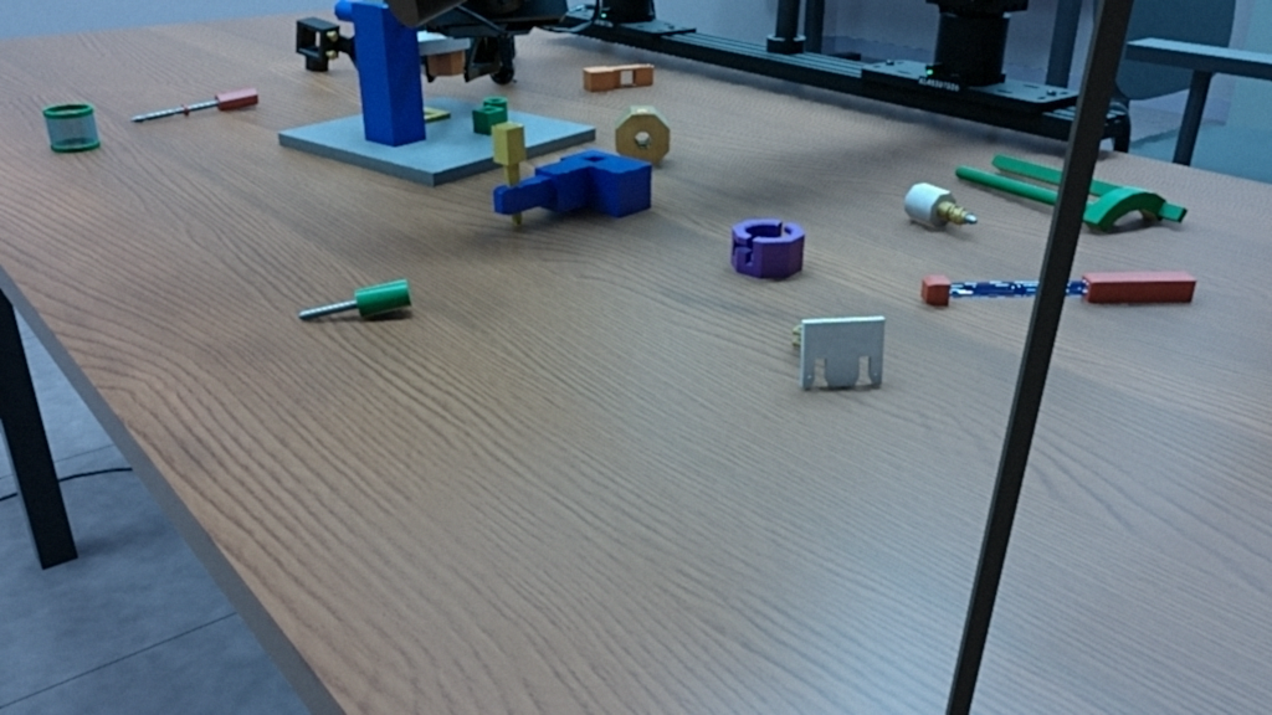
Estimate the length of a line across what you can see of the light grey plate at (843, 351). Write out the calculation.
True span ≈ 4.0 cm
Edge pixels: (801, 354), (883, 350)
Span in the image = √((883 - 801)² + (354 - 350)²) = 82 px
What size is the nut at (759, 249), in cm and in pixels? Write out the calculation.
True span ≈ 4.4 cm
Edge pixels: (731, 249), (803, 249)
Span in the image = 803 - 731 = 72 px
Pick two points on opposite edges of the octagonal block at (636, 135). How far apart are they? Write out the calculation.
True span ≈ 4.5 cm
Edge pixels: (615, 135), (670, 135)
Span in the image = 670 - 615 = 55 px
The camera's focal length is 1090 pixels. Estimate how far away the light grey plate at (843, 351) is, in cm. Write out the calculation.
Distance = focal length × true span / span in the image = 1090 × 4.0 / 82 = 53.2 cm
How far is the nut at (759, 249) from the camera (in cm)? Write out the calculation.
Distance = focal length × true span / span in the image = 1090 × 4.4 / 72 = 66.6 cm
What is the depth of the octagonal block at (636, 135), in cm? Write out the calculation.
Distance = focal length × true span / span in the image = 1090 × 4.5 / 55 = 89.2 cm
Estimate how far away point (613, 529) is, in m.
0.42
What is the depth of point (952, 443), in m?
0.48
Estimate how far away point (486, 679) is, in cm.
34.6
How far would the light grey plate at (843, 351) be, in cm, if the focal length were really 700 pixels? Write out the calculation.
Distance = focal length × true span / span in the image = 700 × 4.0 / 82 = 34.1 cm
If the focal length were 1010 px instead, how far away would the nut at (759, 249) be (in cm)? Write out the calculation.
Distance = focal length × true span / span in the image = 1010 × 4.4 / 72 = 61.7 cm
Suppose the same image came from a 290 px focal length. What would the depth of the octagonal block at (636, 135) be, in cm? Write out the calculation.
Distance = focal length × true span / span in the image = 290 × 4.5 / 55 = 23.7 cm
